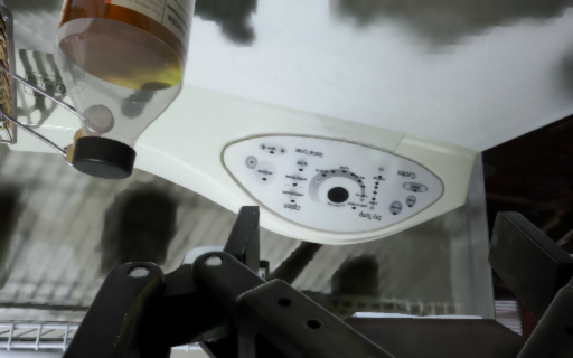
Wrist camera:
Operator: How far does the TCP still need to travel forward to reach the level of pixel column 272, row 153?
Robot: It's 38.6 cm.
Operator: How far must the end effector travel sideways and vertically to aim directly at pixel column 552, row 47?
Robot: You'd go 21.5 cm right and 5.2 cm up.
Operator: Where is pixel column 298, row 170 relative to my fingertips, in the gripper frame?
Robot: You'd move 3.2 cm left, 11.8 cm down and 39.4 cm forward.
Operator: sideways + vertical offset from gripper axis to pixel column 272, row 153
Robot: Shift 6.7 cm left and 9.1 cm down.
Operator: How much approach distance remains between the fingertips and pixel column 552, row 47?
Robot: Pixel column 552, row 47: 28.0 cm.
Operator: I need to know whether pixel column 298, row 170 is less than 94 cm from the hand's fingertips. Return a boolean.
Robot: True
